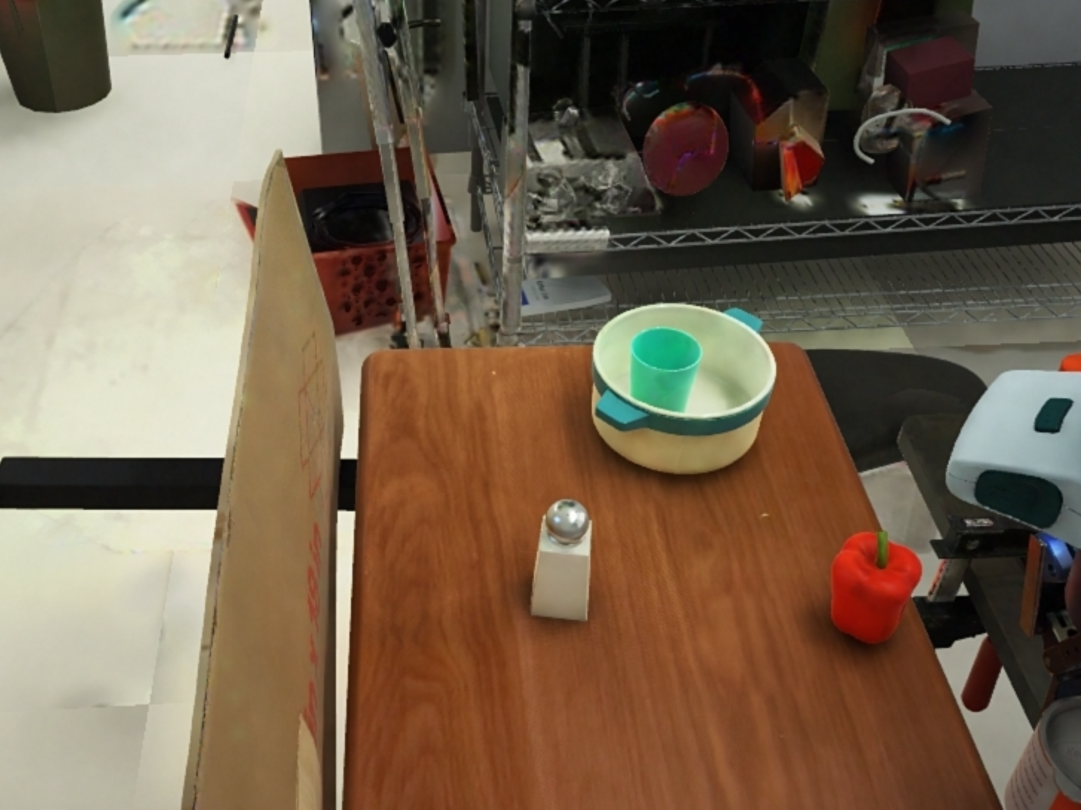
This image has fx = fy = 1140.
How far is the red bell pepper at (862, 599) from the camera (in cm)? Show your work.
Actual size ≈ 6.1 cm
Edge pixels: (846, 632), (891, 542)
Size in the image = √((891 - 846)² + (632 - 542)²) = 101 px
Depth = focal length · actual size / size in the image = 1140 · 6.1 / 101 = 68.9 cm
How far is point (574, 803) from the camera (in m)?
0.601
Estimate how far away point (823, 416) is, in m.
0.833
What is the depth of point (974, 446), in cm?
43.9
